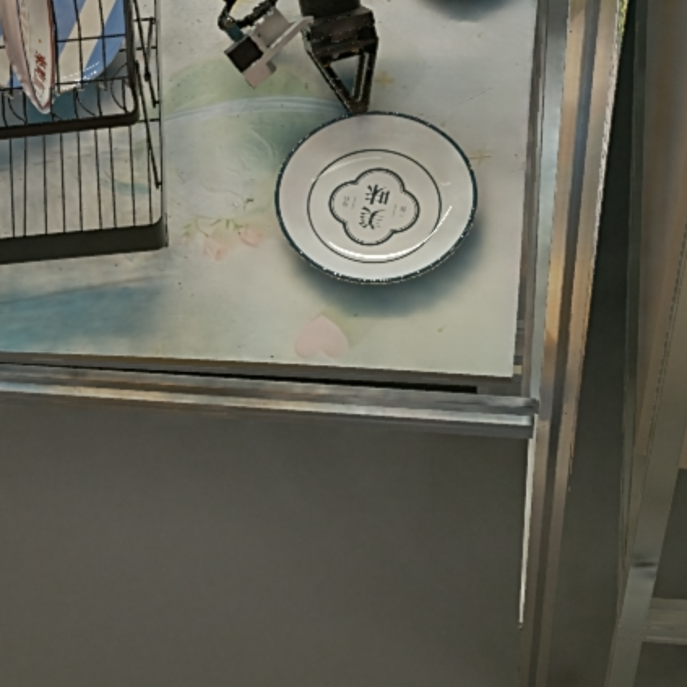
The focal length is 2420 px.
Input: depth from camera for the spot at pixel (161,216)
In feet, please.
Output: Approximately 7.6 feet.
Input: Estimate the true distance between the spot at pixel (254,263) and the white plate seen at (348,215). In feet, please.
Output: Approximately 0.3 feet.
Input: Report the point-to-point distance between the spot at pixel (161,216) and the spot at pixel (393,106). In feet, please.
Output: Approximately 1.0 feet.
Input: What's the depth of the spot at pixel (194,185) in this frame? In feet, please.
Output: Approximately 8.0 feet.
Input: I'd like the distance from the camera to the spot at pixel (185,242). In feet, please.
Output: Approximately 7.9 feet.
